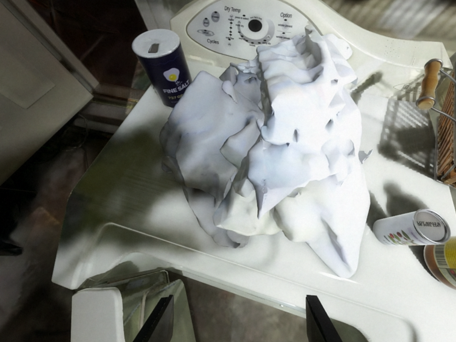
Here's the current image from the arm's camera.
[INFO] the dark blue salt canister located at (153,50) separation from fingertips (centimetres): 37.8
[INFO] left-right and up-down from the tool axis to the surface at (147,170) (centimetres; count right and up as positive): [-19.2, 6.8]
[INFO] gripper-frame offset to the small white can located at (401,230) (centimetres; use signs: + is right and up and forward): [21.6, -1.1, 14.7]
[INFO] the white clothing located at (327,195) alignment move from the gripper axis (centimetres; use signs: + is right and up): [11.9, 3.5]
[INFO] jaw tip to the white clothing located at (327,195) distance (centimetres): 19.8
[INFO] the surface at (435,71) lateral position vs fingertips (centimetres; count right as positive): 31.1
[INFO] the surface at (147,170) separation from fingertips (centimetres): 32.3
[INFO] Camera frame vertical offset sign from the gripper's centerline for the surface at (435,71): up
